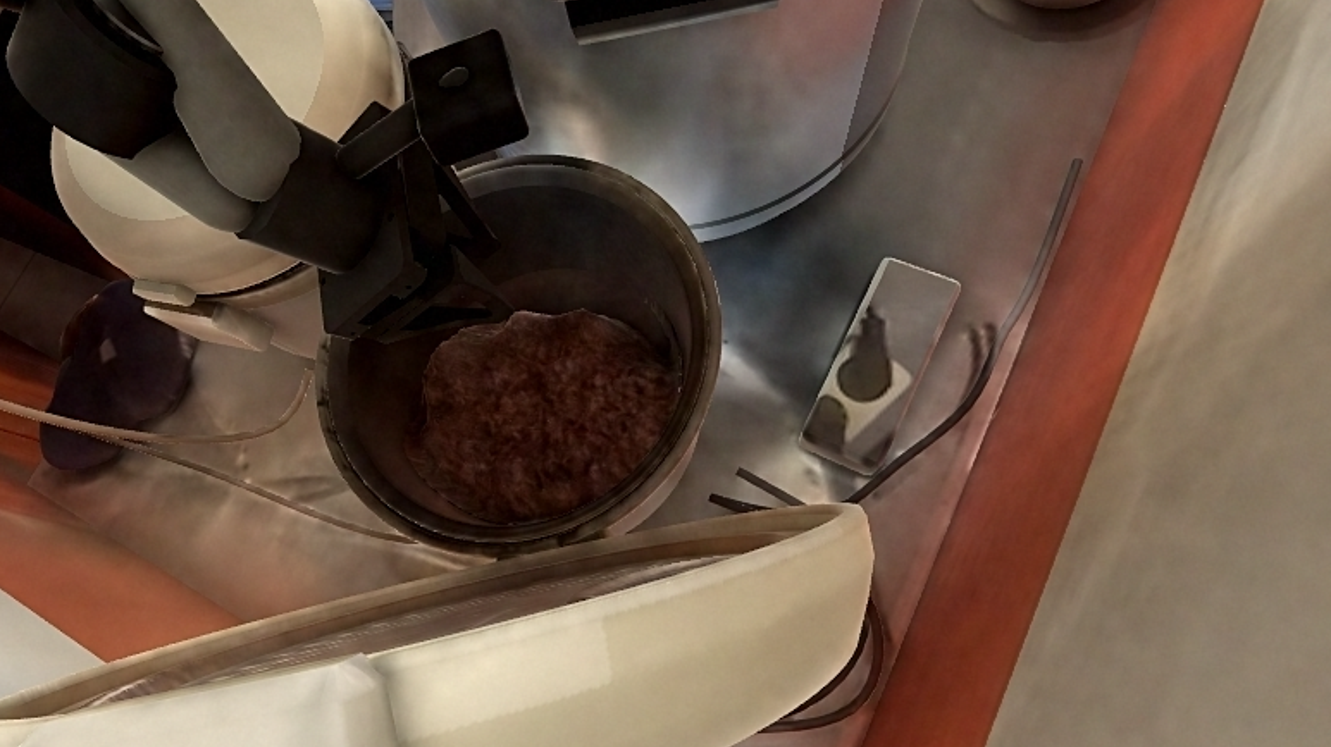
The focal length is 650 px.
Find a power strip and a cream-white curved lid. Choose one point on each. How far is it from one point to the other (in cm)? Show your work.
Power strip: at (896, 336), depth ~ 50.8 cm
Cream-white curved lid: at (372, 703), depth ~ 9.1 cm
Gap in the image plane ~ 29.9 cm
Depth gap = 50.8 - 9.1 = 41.7 cm
Total distance = sqrt(gap in the image plane**2 + depth gap**2) = sqrt(29.9**2 + 41.7**2) = 51.3 cm
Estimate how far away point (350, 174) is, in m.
0.285
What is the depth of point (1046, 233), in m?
0.540
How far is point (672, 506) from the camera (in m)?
0.544
